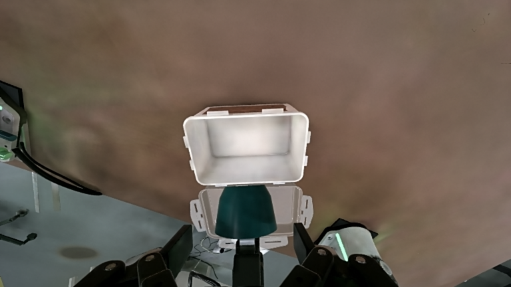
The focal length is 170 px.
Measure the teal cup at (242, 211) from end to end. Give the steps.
Real size ≈ 5.6 cm
Endpoints: (217, 211), (273, 211)
Apparent size = 273 − 217 = 56 px
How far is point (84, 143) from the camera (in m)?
0.416
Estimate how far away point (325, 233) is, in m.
0.554
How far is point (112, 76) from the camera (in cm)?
35.0
